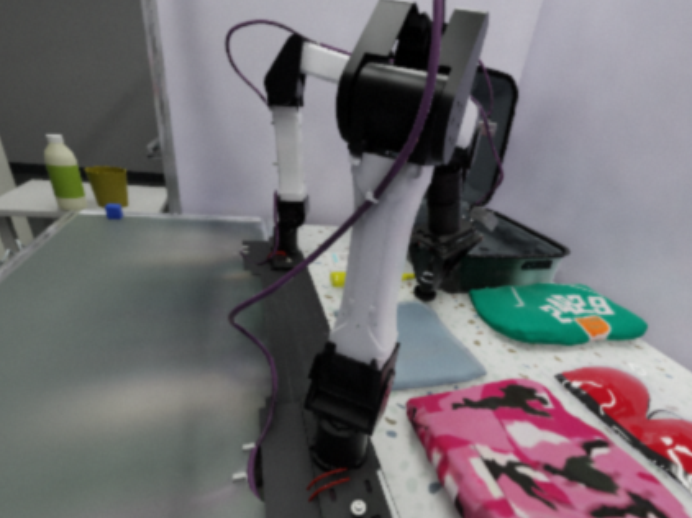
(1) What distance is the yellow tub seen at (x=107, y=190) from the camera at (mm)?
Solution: 1135 mm
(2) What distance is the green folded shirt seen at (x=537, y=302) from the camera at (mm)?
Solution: 746 mm
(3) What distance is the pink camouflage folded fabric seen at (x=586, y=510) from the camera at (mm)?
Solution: 305 mm
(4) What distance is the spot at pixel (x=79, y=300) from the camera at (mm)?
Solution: 685 mm
